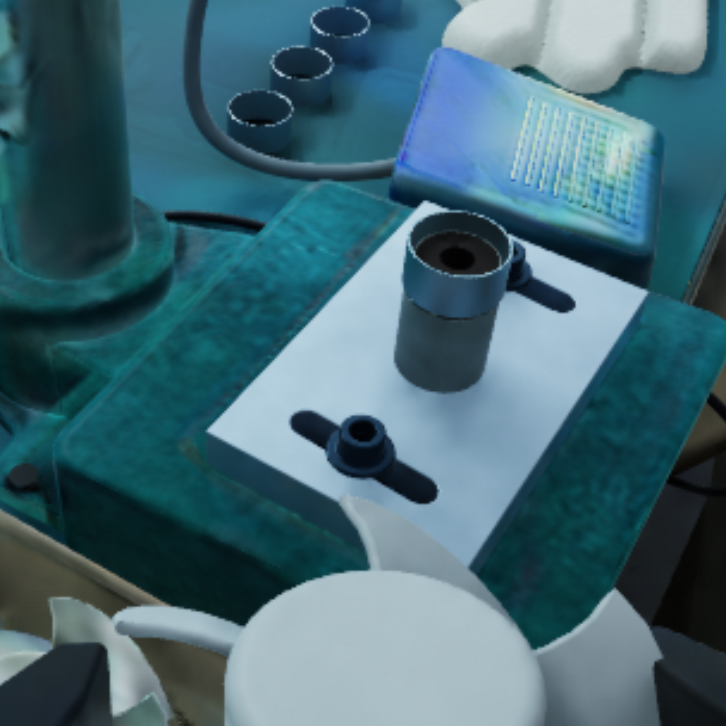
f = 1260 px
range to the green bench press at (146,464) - 27.1 cm
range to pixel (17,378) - 31.5 cm
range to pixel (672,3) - 48.8 cm
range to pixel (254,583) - 26.4 cm
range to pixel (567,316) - 30.0 cm
